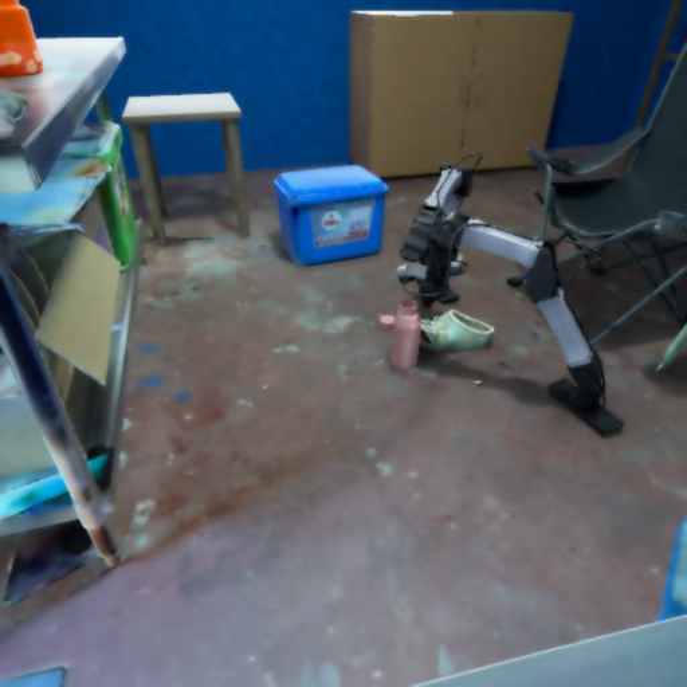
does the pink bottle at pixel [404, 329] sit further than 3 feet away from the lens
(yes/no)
yes
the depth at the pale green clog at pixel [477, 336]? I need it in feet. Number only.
5.0
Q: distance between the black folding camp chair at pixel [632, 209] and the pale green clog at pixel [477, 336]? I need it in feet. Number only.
2.4
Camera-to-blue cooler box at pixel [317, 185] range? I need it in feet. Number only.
6.2
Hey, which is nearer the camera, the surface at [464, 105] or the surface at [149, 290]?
surface at [149, 290]
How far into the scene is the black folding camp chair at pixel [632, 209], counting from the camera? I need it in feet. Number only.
5.6
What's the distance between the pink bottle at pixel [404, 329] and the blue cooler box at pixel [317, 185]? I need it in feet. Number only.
2.6
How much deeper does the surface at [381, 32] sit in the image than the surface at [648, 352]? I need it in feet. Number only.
2.9
